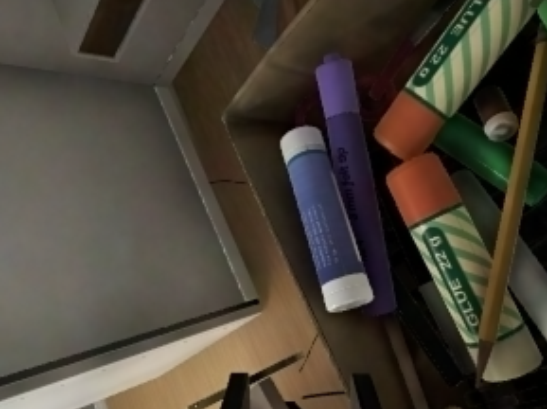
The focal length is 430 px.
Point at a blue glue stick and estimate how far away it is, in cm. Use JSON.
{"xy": [324, 233], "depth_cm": 20.1}
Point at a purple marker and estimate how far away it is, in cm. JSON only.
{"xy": [364, 199], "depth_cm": 20.9}
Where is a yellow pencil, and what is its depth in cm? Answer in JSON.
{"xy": [525, 156], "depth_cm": 17.5}
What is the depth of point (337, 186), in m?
0.22
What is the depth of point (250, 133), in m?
0.24
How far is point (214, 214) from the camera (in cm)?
186.5
